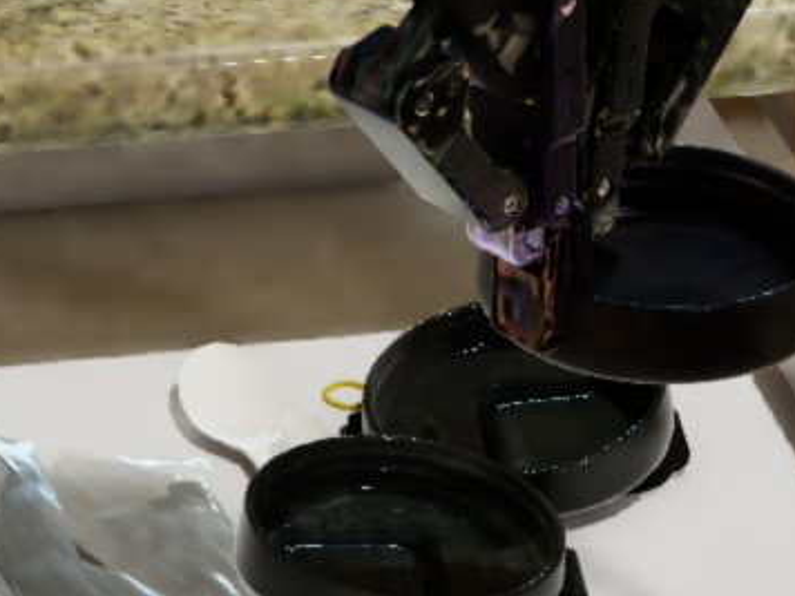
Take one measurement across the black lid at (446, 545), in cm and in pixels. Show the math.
Real span ≈ 9.6 cm
Opposite edges: (235, 545), (564, 545)
Span in the image = 564 - 235 = 329 px
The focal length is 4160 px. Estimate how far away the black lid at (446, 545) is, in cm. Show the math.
Distance = focal length · real span / span in the image = 4160 · 9.6 / 329 = 121.4 cm
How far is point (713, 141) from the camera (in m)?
1.40
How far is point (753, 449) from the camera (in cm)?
129.9
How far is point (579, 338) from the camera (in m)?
1.05
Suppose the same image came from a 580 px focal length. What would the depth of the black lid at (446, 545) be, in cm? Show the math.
Distance = focal length · real span / span in the image = 580 · 9.6 / 329 = 16.9 cm
